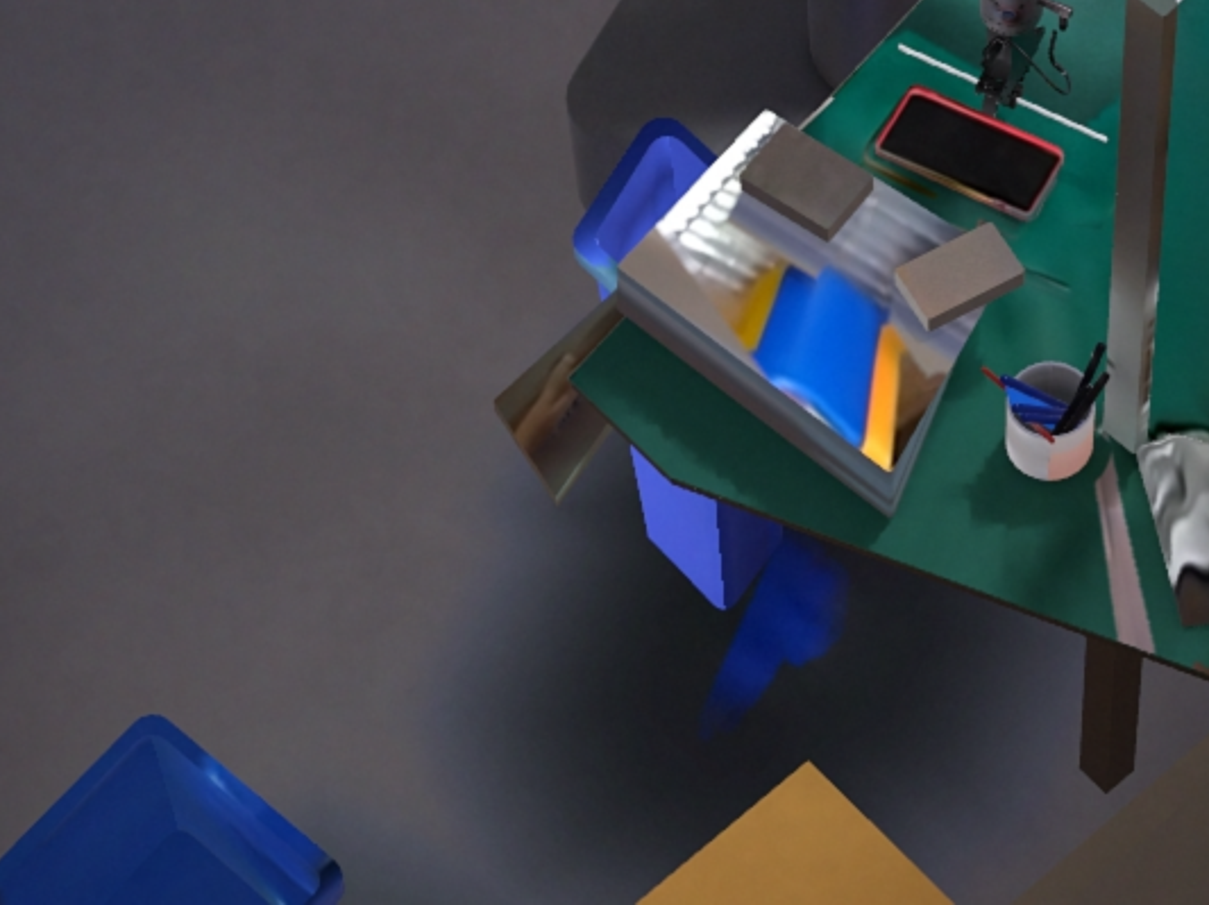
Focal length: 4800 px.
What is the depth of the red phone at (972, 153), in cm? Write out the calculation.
Physical size ≈ 16.6 cm
Edges: (891, 116), (1049, 188)
Size in the image = √((1049 − 891)² + (188 − 116)²) = 174 px
Distance from the camera = focal length × physical size ÷ size in the image = 4800 × 16.6 ÷ 174 = 457.9 cm
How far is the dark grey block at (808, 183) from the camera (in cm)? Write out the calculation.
Physical size ≈ 10.5 cm
Edges: (757, 152), (854, 211)
Size in the image = √((854 − 757)² + (211 − 152)²) = 114 px
Distance from the camera = focal length × physical size ÷ size in the image = 4800 × 10.5 ÷ 114 = 442.1 cm
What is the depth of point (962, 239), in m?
4.309
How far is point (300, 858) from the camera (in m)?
4.712
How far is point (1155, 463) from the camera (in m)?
4.288
